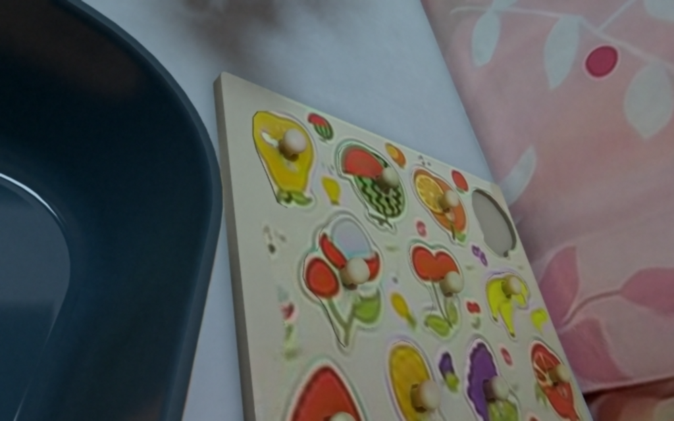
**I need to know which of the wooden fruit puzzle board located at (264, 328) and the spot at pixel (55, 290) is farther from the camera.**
the wooden fruit puzzle board located at (264, 328)

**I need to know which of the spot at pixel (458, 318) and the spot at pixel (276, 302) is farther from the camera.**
the spot at pixel (458, 318)

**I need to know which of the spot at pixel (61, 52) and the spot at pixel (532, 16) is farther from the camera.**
the spot at pixel (532, 16)

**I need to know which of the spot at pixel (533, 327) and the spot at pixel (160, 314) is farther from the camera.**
the spot at pixel (533, 327)

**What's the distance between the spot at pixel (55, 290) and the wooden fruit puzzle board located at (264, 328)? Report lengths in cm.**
7.6 centimetres

